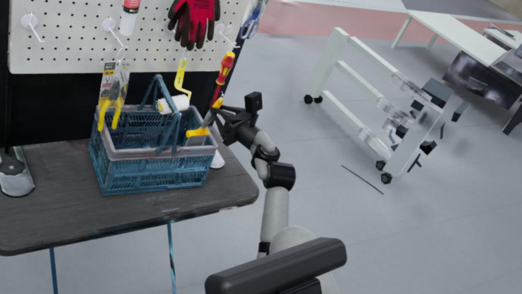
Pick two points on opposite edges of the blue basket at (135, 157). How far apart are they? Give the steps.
True size ~ 28.9 cm
Edge pixels: (148, 87), (156, 191)
Apparent size = sqrt((156 - 148)**2 + (191 - 87)**2) = 104 px
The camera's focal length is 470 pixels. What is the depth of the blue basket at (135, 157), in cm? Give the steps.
Depth = focal length * true size / apparent size = 470 * 28.9 / 104 = 130.6 cm
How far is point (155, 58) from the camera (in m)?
1.316
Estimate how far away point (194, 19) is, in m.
1.103
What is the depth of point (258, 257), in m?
1.013
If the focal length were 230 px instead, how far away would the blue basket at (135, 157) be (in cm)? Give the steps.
Depth = focal length * true size / apparent size = 230 * 28.9 / 104 = 63.9 cm
